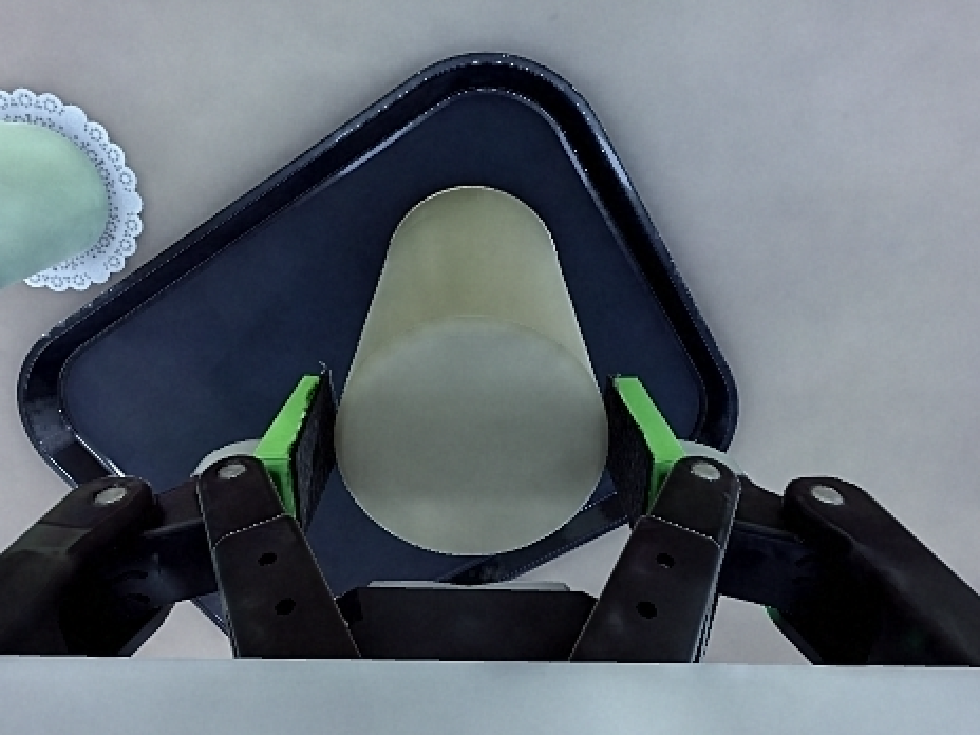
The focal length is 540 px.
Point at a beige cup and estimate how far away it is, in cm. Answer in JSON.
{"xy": [423, 436], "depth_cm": 12.5}
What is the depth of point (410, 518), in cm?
13.2
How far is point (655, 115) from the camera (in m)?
0.26
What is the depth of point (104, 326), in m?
0.28
